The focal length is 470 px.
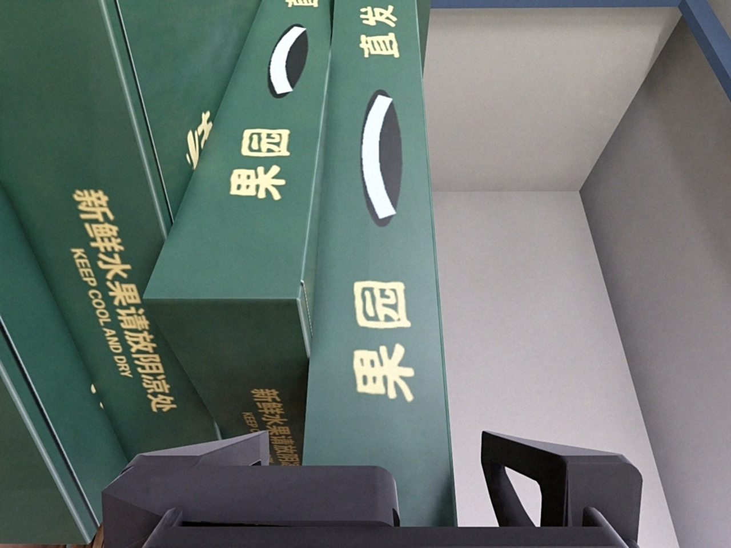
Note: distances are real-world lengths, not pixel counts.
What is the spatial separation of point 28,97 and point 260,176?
0.102 m

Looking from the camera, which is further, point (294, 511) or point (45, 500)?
point (45, 500)

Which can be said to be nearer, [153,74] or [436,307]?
[153,74]

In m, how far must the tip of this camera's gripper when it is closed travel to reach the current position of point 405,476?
0.020

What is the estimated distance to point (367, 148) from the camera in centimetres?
29.9

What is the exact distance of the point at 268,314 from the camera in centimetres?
20.4

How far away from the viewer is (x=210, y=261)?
0.210m

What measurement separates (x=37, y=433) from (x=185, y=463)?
0.157 metres

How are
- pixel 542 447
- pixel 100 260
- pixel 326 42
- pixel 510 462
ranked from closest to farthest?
pixel 542 447
pixel 510 462
pixel 100 260
pixel 326 42

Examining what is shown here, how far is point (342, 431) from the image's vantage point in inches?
8.39

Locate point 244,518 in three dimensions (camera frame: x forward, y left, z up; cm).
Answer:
(10.5, 2.7, -5.4)

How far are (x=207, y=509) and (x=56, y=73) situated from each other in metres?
0.169

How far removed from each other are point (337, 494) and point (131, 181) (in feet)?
0.530

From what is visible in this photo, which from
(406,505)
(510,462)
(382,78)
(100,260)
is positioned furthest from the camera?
(382,78)

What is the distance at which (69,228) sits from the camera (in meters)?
0.217

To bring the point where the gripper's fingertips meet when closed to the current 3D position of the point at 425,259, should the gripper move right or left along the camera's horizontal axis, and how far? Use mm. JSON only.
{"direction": "right", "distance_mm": 29}

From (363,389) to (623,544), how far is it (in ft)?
0.452

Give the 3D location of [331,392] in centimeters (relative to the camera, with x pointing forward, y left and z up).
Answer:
(22.2, 1.6, -5.6)

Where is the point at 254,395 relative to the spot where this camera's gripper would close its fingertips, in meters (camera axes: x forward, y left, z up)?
(0.063, 0.066, 0.005)

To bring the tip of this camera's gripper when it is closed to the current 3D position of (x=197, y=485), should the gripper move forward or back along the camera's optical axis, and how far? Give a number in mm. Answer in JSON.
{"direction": "back", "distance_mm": 84}

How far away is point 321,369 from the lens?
22.8 cm

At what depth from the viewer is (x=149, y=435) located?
29.7 centimetres

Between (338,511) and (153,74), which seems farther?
(153,74)

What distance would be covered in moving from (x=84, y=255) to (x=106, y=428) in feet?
0.401

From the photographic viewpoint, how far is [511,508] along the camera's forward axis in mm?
170

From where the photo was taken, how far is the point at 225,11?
0.307 m

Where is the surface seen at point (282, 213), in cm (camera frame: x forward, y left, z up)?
(23.0, 4.0, 2.9)
